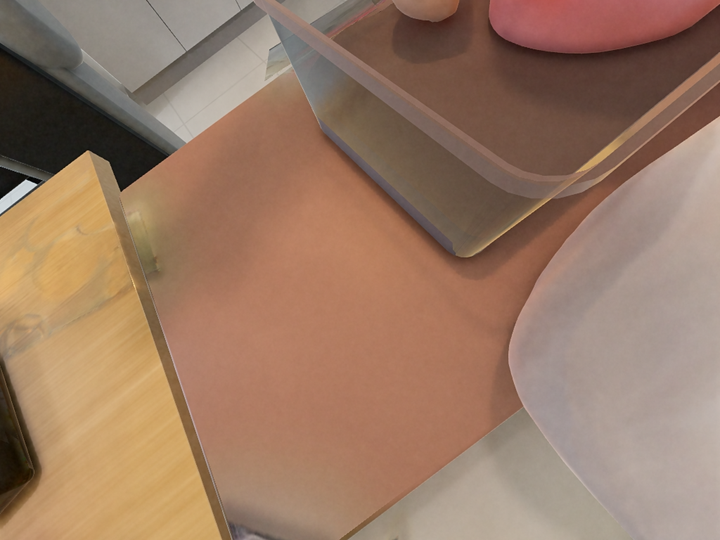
camera to the clear storage box at (484, 194) distance pls
Reply in plain English. I'd estimate 0.097 metres.
Which is at a greater distance from the camera, the spot at (498, 16) or the spot at (638, 204)? Reply in plain English. That would be the spot at (498, 16).
which one is more distant the spot at (134, 275) or the spot at (94, 81)
Reply in plain English. The farther one is the spot at (94, 81).
